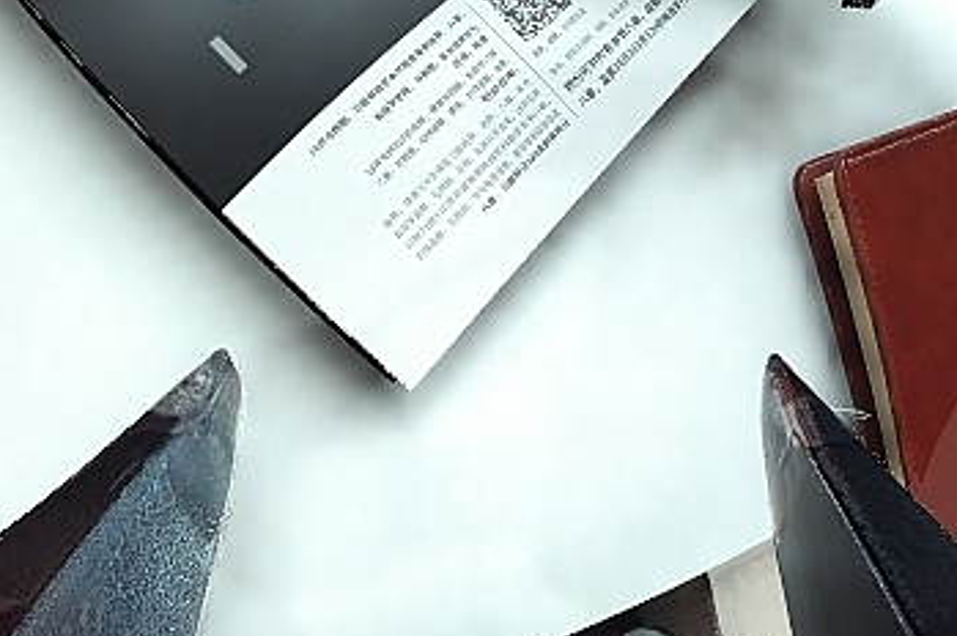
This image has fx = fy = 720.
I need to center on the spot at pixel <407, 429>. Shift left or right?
Left.
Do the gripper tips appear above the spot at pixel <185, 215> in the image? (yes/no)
No.
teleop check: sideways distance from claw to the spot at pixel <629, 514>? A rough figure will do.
Right 3 cm.
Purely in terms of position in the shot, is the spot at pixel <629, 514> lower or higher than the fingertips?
Lower.
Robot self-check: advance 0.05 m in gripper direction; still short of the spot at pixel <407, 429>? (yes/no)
No.
